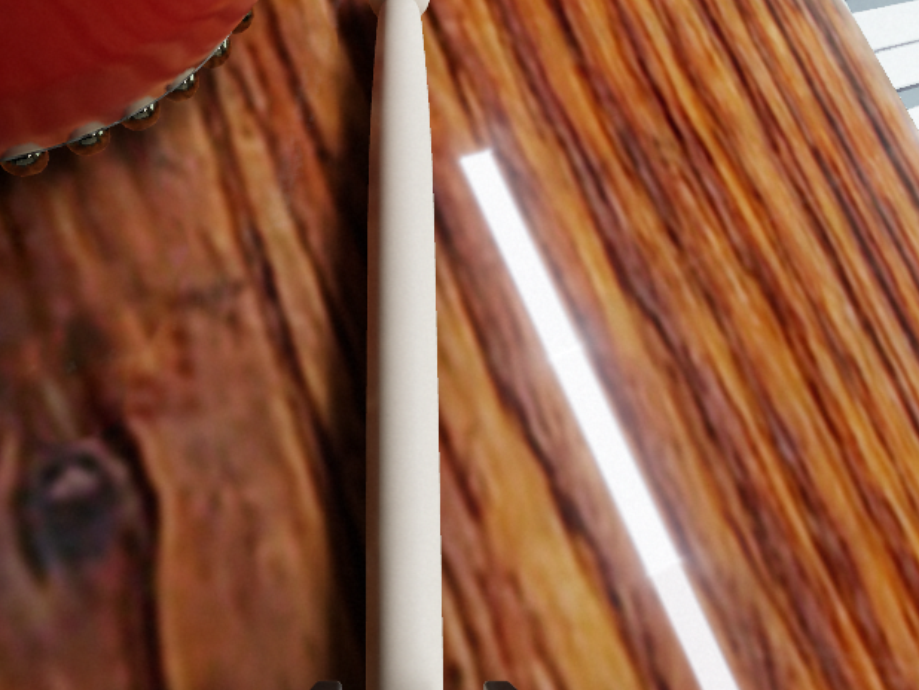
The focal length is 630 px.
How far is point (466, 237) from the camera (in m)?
0.159
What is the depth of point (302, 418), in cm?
13.7
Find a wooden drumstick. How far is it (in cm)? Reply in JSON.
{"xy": [406, 310], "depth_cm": 13.1}
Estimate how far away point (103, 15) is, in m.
0.088
